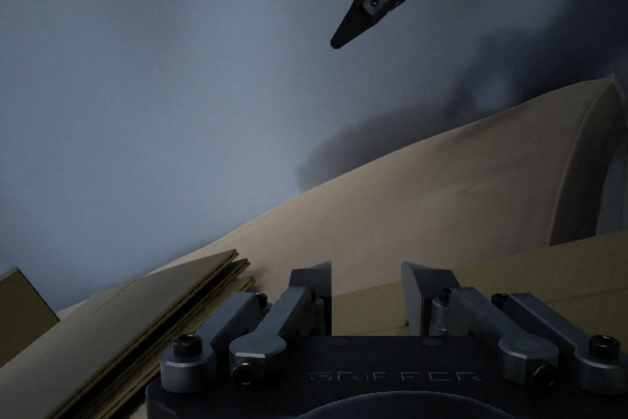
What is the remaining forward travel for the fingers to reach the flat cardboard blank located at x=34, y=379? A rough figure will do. 23 centimetres.
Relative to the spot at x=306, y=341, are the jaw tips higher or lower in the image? Higher.
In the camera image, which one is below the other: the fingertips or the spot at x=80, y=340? The spot at x=80, y=340.
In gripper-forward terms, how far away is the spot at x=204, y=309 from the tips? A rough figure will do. 24 centimetres.
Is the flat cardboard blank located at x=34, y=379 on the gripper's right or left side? Left.
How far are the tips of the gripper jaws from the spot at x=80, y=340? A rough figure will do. 38 centimetres.
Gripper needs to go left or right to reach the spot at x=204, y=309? Left.
